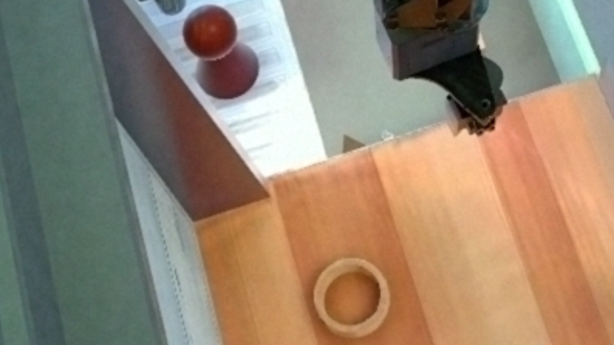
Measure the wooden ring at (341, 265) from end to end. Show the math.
Real span ≈ 4.1 cm
Edge pixels: (351, 258), (351, 336)
Span in pixels = 336 - 258 = 78 px
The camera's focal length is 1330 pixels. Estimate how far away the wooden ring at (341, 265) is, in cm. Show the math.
Depth = focal length × real span / span in pixels = 1330 × 4.1 / 78 = 69.9 cm
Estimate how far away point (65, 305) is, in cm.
37.1
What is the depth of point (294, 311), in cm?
72.9
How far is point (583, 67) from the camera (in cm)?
78.8
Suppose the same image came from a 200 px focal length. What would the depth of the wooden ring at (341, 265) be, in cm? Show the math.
Depth = focal length × real span / span in pixels = 200 × 4.1 / 78 = 10.5 cm
